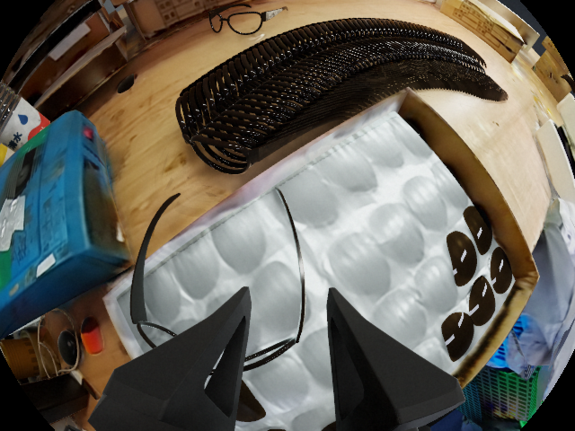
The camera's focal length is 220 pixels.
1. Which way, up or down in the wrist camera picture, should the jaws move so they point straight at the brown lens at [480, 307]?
down
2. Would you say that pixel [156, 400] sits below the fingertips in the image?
yes
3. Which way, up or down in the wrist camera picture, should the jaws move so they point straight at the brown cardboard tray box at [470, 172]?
up
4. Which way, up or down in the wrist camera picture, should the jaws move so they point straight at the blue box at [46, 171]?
up
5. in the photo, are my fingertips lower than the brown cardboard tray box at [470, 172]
yes
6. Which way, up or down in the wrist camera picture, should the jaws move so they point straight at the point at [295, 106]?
up
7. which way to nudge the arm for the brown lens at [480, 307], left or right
right
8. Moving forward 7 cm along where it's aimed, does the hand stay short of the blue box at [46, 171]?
no
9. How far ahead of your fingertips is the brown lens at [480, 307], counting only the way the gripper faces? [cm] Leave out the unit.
2.8
